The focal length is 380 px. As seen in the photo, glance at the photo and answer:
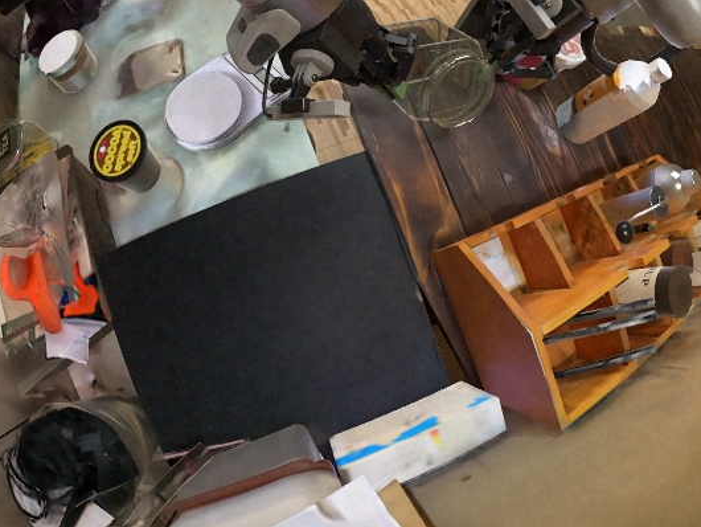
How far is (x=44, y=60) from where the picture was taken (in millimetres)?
464

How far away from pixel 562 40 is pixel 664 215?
280mm

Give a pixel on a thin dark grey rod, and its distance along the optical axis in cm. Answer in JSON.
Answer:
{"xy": [603, 329], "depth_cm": 35.7}

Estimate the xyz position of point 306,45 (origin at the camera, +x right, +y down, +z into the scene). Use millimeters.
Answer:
(-40, -185, 285)

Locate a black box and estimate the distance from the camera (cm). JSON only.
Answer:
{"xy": [303, 262], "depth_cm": 48.3}

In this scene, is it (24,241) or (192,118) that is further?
(192,118)

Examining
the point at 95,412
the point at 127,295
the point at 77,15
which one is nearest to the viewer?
the point at 95,412

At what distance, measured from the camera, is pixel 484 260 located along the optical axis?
1.596ft

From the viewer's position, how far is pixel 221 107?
22.12 inches

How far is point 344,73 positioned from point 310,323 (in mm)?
299

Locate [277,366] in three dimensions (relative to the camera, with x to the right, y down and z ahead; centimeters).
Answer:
(-9.4, 13.0, 46.6)

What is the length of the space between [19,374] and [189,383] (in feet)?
0.932

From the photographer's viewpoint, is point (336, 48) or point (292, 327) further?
point (292, 327)

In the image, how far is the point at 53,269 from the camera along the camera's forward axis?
40.7cm

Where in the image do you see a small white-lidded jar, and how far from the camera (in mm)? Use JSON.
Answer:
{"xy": [73, 78], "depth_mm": 515}

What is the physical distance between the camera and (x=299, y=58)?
0.297 meters

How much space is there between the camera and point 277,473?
1.039 feet

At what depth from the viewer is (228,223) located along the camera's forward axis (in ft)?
1.551

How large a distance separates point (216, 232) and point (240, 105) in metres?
0.238

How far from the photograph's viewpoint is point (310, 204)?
491mm
